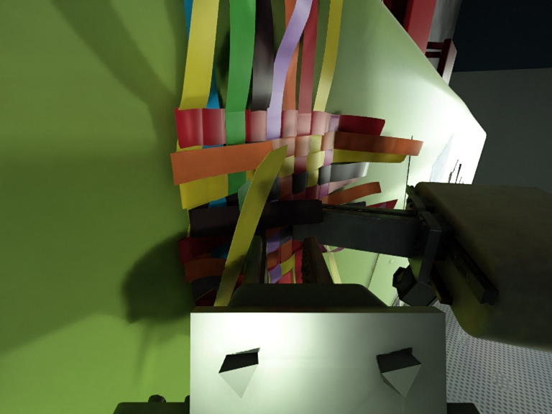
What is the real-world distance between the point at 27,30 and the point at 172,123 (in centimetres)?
4.8

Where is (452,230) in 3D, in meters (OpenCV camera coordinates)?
(0.098, 0.013, 0.146)

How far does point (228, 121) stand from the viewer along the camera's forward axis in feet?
0.42

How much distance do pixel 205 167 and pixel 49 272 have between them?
70 millimetres

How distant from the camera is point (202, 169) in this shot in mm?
124

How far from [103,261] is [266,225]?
0.08m

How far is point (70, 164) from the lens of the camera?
89mm

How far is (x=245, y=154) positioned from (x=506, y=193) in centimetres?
19.1

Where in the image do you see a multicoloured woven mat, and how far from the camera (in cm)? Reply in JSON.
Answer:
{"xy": [217, 193], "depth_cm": 13.7}

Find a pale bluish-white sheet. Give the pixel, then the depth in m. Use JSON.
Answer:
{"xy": [438, 176], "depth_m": 0.716}

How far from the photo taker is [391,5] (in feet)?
4.30

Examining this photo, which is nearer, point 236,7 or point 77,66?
point 77,66

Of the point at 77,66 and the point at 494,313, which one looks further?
the point at 494,313

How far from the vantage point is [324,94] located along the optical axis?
0.18 m

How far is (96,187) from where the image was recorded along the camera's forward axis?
3.81 inches

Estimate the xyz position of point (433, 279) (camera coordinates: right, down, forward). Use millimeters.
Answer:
(94, 43, 158)

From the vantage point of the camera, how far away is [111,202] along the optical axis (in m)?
0.10

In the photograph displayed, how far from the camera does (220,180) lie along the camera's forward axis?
13.6 centimetres

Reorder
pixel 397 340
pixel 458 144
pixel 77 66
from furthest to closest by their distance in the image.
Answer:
pixel 458 144, pixel 77 66, pixel 397 340
